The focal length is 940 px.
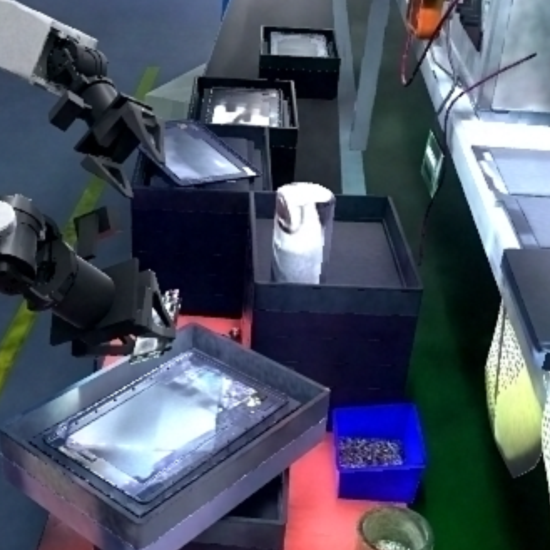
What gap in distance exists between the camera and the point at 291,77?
2639 mm

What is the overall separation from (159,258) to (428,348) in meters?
0.467

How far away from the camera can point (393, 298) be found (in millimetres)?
1234

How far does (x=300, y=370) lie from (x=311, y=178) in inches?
37.94

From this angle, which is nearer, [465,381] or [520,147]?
[520,147]

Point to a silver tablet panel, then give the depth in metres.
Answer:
(162, 437), 1.014 metres

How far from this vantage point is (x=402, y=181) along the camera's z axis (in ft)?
7.203

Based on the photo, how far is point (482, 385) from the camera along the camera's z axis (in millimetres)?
1482

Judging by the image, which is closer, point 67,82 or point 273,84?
point 67,82

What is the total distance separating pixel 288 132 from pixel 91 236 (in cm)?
100.2

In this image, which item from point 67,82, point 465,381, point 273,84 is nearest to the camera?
point 67,82

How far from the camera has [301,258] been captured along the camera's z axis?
3.986 feet

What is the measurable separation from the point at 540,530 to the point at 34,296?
29.08 inches

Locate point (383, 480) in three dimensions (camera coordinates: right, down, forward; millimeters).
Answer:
(139, 263, 1198)

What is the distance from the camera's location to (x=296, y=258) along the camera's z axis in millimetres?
1216

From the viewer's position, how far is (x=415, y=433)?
4.100ft

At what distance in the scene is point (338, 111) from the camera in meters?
2.602

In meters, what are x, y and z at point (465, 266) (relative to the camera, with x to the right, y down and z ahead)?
(0.363, -0.014, 1.838)
